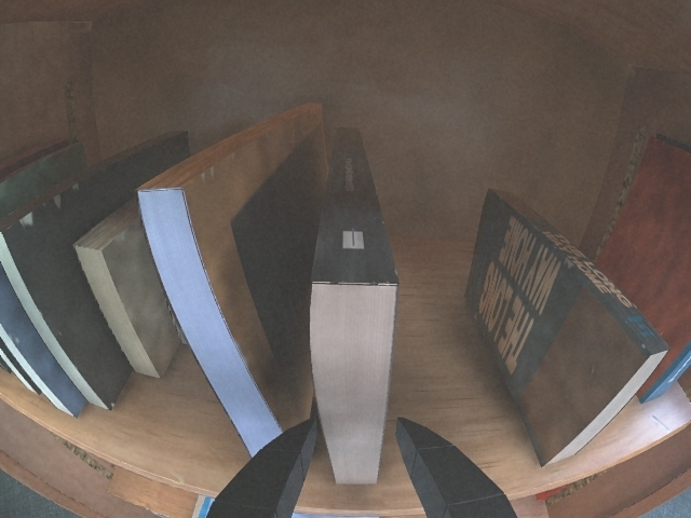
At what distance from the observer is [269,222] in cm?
11.4

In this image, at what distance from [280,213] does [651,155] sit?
1.098 feet

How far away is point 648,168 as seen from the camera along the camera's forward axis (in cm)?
18.6

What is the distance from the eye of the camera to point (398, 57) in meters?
0.269

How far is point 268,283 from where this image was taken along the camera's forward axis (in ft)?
0.361

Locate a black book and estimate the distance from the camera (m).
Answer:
(78, 351), 0.126 m

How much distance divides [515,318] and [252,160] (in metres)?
0.188

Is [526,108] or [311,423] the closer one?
[311,423]

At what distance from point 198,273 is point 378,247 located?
4.4cm

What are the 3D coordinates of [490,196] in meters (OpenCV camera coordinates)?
(0.113, -0.048, 0.219)

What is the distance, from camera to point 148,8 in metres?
0.224

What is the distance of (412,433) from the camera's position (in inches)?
3.36

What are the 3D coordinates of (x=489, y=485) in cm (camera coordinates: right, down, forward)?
(3.7, 5.8, 5.9)

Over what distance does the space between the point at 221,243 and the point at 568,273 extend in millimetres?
161

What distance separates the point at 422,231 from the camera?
1.240ft

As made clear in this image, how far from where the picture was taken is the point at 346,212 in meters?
0.091

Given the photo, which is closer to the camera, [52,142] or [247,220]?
[247,220]

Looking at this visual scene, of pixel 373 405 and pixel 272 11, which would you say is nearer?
pixel 373 405
